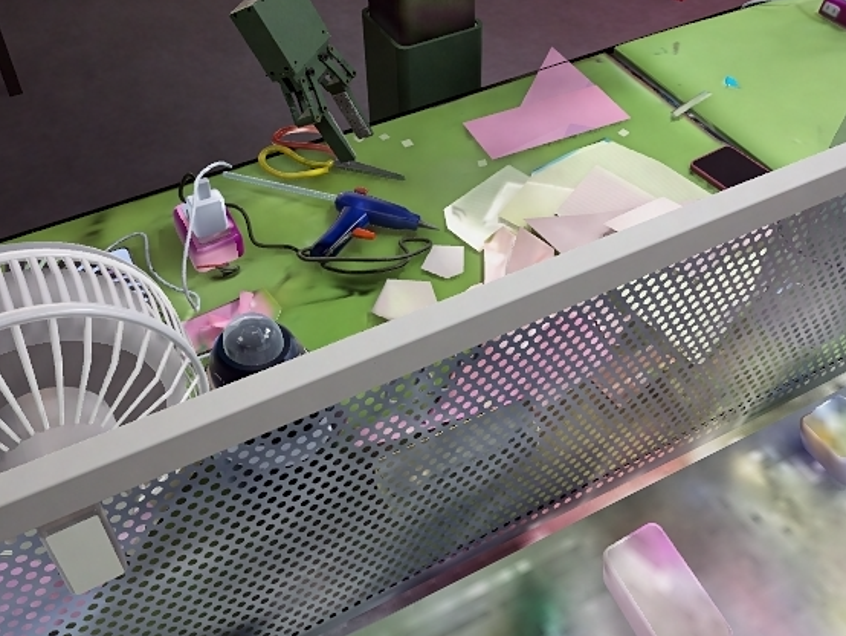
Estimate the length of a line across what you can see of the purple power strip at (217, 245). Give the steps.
Physical span: about 6.3 cm
Edge pixels: (191, 259), (241, 234)
Apparent span = sqrt((241 - 191)^2 + (259 - 234)^2) = 56 px
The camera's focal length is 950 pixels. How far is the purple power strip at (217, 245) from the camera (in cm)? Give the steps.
Distance = focal length * physical span / apparent span = 950 * 6.3 / 56 = 106.9 cm
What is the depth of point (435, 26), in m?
1.388
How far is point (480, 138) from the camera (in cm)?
125.4
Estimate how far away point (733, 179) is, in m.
1.162
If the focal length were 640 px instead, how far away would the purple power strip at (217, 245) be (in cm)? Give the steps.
Distance = focal length * physical span / apparent span = 640 * 6.3 / 56 = 72.0 cm
